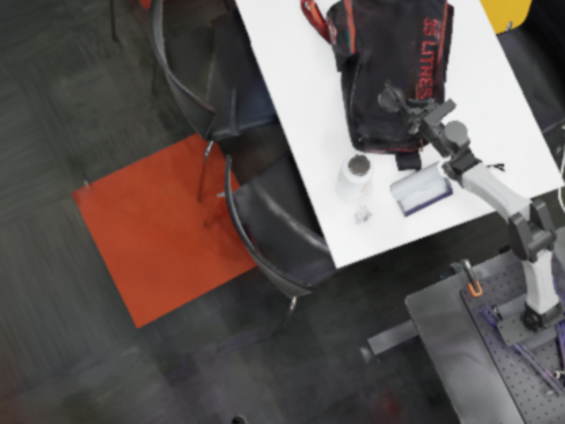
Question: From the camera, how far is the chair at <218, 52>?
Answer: About 2.43 m

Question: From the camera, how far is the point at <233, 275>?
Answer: About 2.70 m

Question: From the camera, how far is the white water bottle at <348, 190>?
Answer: About 1.94 m

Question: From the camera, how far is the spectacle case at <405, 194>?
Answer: About 2.05 m

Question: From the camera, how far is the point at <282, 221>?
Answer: About 2.30 m

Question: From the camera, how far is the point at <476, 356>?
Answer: About 1.87 m

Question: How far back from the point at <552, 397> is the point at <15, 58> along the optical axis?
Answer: About 1.04 m

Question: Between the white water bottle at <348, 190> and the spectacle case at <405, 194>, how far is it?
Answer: About 0.22 m

